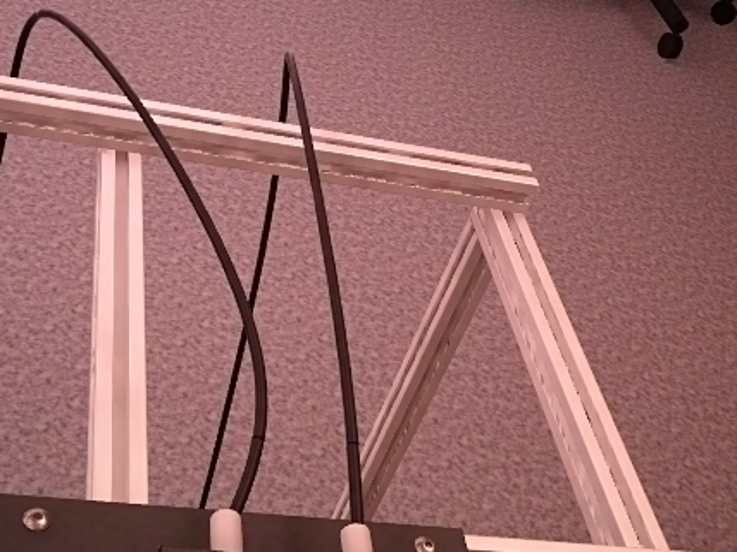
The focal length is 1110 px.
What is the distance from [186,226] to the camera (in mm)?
1546

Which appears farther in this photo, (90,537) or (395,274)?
(395,274)

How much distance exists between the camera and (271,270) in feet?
5.011

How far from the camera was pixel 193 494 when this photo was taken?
1.187 m

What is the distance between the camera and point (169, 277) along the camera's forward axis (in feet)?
4.757

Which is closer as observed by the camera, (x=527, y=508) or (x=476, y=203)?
(x=476, y=203)

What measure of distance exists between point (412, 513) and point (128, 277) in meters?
0.849

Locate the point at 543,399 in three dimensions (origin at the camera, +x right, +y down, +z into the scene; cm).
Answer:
(8.1, 5.8, 52.3)

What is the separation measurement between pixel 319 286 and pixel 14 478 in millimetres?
543

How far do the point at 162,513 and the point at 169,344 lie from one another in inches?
39.90

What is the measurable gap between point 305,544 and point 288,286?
1.155 m

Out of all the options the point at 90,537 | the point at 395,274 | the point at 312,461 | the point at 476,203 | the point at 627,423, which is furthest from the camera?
the point at 395,274

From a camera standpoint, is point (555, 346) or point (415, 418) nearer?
point (555, 346)

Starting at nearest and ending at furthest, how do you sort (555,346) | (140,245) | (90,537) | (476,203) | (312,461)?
(90,537) < (140,245) < (555,346) < (476,203) < (312,461)

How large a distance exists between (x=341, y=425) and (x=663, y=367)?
1.799ft

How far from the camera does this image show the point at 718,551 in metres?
1.376

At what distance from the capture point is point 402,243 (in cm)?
167.5

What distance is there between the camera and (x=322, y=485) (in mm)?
1255

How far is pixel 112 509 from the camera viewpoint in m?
0.350

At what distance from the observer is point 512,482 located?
4.447ft

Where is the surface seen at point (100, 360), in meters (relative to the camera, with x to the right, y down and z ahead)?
(-0.106, 0.033, 0.431)

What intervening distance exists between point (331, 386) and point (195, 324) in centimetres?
19.0

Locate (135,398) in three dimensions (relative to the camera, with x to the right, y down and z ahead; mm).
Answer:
(-90, 47, 421)
